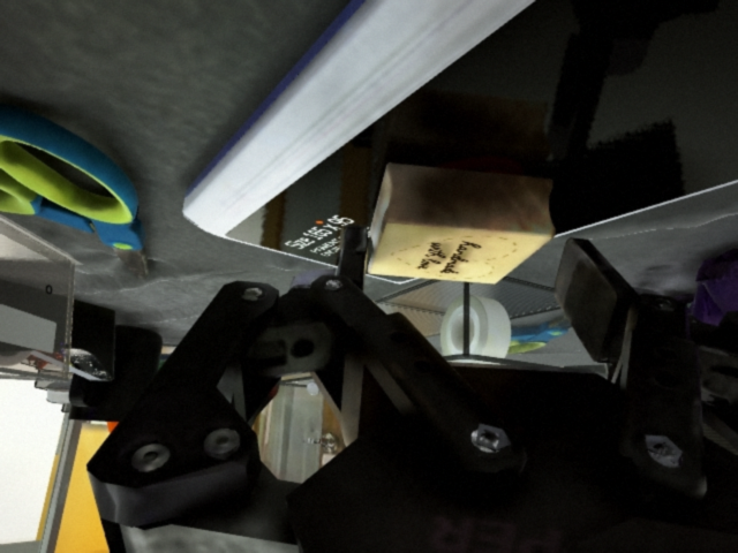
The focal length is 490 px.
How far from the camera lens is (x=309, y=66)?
12.6cm

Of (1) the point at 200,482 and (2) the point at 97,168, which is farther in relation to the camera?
(2) the point at 97,168

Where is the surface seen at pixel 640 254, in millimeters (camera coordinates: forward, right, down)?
(261, 144, -12)

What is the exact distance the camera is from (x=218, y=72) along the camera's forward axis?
0.469ft

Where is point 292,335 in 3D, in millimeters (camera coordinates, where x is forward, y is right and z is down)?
(114, -18, 14)

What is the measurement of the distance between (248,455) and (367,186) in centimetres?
10.8

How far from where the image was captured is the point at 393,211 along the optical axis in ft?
0.446

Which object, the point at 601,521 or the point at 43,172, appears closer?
the point at 601,521

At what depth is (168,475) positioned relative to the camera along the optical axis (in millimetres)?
69

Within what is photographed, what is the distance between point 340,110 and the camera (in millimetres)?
128

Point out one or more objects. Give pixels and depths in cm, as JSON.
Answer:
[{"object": "small square block", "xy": [456, 235], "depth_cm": 14.2}]

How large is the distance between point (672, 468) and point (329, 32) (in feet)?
0.370

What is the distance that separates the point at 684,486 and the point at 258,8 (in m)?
0.128

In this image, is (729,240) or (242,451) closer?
(242,451)

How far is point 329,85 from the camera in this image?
122 millimetres

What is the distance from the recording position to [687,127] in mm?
124

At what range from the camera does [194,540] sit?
0.072 metres

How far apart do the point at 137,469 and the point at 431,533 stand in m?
0.042
